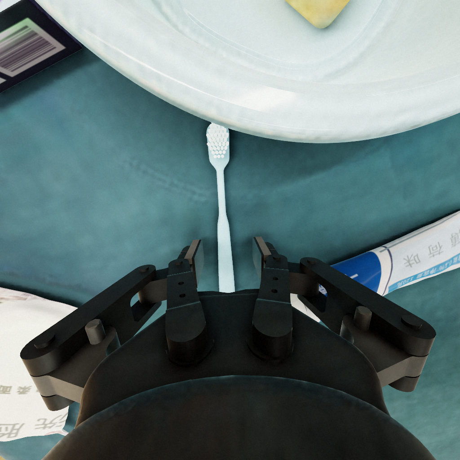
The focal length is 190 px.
### From the wrist camera view, how far is the toothbrush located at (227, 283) from the fingertips?
Around 35 mm.

### How long is a straight line from the fingertips to point (297, 15)?
Around 161 mm.

### How far forward along the gripper's pointing direction does point (33, 220) sit relative to the gripper's fingertips?
Around 11 mm.

### TCP to point (17, 446), side/vertical/depth components?
Left 268 mm, down 271 mm, forward 6 mm.

### Left/right offset of point (33, 220) with respect to the end effector?
Left 158 mm.

